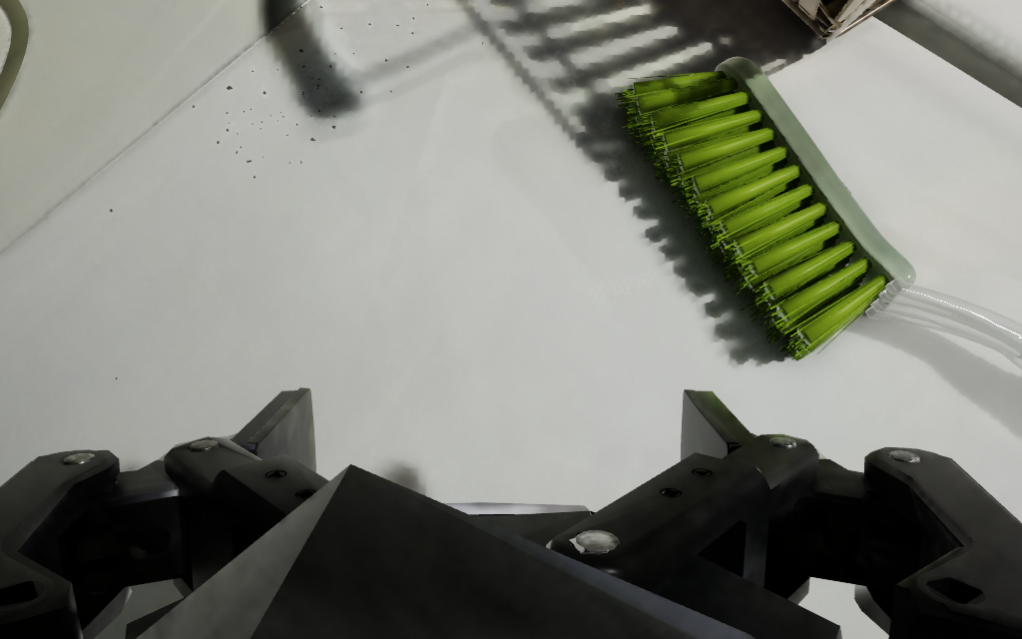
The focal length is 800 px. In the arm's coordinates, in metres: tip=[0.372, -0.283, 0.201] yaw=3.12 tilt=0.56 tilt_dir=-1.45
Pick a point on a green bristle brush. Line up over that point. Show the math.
Green bristle brush: pixel (745, 120)
Going straight down, the gripper lands at: (527, 485)
Gap right in the image ≈ 0.086 m
Gap up in the image ≈ 0.132 m
Image right, in the arm's axes = (cos(yaw), sin(yaw)) = (cos(3.12), sin(3.12)) = (-1.000, 0.022)
Image up, in the arm's axes = (-sin(yaw), cos(yaw)) = (-0.022, -1.000)
Move = gap right × image right + gap up × image up = 0.086 × (-1.000, 0.022) + 0.132 × (-0.022, -1.000) = (-0.089, -0.130) m
Target = tip + move = (0.372, -0.283) + (-0.089, -0.130) = (0.283, -0.413) m
Length of the move = √((-0.089)² + (-0.130)²) = 0.158 m
Lined up before the move (within 0.02 m)? 0.158 ≥ 0.02, so no
